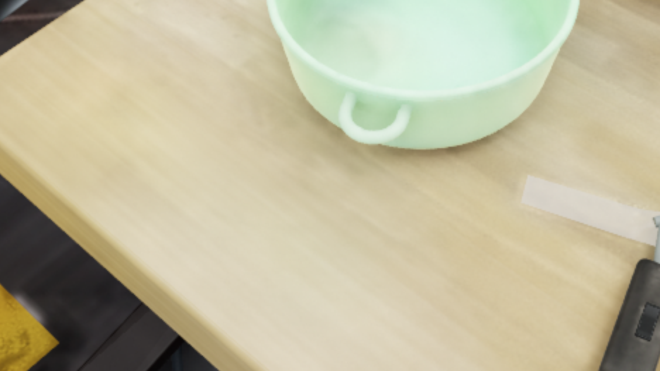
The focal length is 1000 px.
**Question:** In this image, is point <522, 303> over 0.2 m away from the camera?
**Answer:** yes

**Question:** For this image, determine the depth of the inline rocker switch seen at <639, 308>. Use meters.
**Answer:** 0.425 m

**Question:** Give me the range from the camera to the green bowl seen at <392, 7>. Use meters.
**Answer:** 0.560 m

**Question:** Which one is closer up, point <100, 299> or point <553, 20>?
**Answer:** point <553, 20>

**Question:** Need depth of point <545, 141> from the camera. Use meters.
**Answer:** 0.502 m

